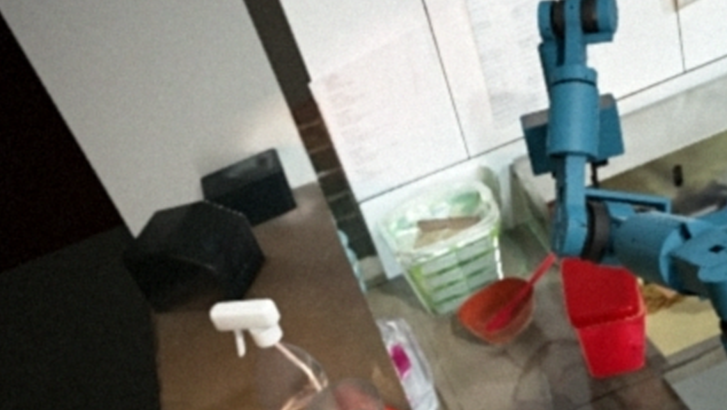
From the camera's viewpoint, the closer of the black box located at (179, 270) and the green tub located at (479, 249) is the black box.
The width of the black box located at (179, 270) is 0.2 metres.
